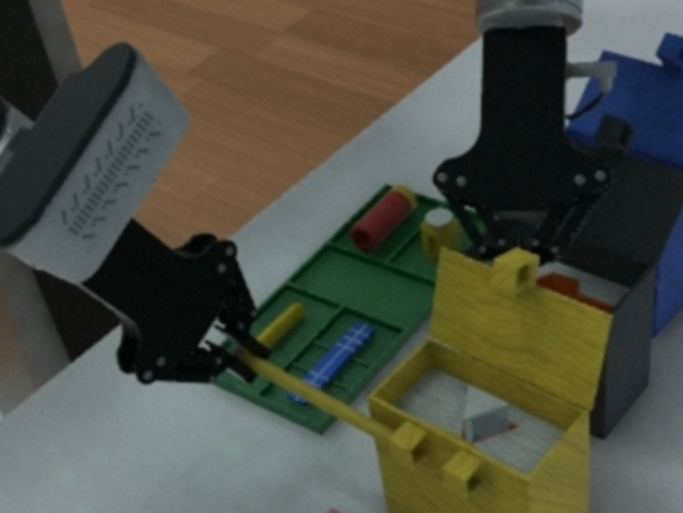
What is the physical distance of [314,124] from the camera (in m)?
2.396

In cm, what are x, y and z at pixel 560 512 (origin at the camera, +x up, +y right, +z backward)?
(-13.3, 11.4, -59.4)

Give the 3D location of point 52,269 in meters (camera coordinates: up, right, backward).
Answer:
(-0.005, -0.118, -0.462)

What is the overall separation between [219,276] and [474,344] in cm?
14.2

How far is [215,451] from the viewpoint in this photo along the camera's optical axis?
72.1 centimetres

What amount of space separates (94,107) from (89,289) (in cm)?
13.7

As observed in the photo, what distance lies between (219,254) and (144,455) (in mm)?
182

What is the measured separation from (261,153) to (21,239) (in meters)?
1.906

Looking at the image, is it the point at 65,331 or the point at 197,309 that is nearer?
the point at 197,309

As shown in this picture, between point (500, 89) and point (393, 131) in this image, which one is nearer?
point (500, 89)

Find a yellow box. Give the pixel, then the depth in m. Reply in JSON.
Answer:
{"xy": [503, 506], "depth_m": 0.575}

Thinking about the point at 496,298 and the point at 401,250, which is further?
the point at 401,250

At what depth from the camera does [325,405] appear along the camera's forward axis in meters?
0.614

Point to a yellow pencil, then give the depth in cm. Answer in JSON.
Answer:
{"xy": [327, 401], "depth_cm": 61.4}

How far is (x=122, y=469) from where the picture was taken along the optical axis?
0.719 m

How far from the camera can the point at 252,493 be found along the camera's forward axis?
69.0cm

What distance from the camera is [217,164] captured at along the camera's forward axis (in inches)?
91.83

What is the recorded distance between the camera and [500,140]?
60.3 cm

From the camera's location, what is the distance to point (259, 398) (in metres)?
0.739
